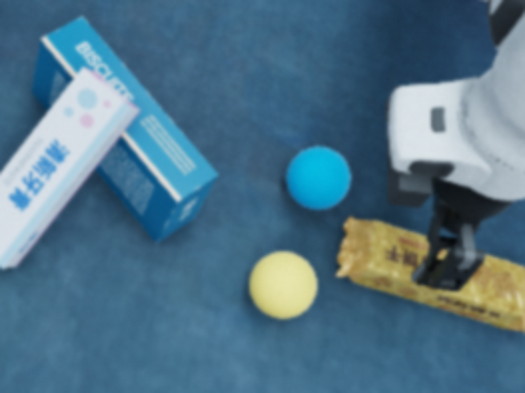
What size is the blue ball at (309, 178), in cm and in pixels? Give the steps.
True size ≈ 6.1 cm
Opposite edges: (287, 178), (350, 178)
Apparent size = 350 − 287 = 63 px
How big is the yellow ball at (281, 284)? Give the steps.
True size ≈ 6.1 cm
Opposite edges: (253, 270), (313, 300)
Apparent size = √((313 − 253)² + (300 − 270)²) = 67 px
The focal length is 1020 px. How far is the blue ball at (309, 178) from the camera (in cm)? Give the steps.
Distance from the camera = focal length × true size / apparent size = 1020 × 6.1 / 63 = 98.8 cm
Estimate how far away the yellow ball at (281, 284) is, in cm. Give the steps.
Distance from the camera = focal length × true size / apparent size = 1020 × 6.1 / 67 = 92.9 cm
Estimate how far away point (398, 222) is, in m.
1.041
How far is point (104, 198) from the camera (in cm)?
98.8
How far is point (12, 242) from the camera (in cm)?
89.9
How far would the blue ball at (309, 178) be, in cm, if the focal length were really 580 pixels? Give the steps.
Distance from the camera = focal length × true size / apparent size = 580 × 6.1 / 63 = 56.2 cm
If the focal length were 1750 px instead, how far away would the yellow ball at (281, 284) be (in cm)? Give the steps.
Distance from the camera = focal length × true size / apparent size = 1750 × 6.1 / 67 = 159.3 cm
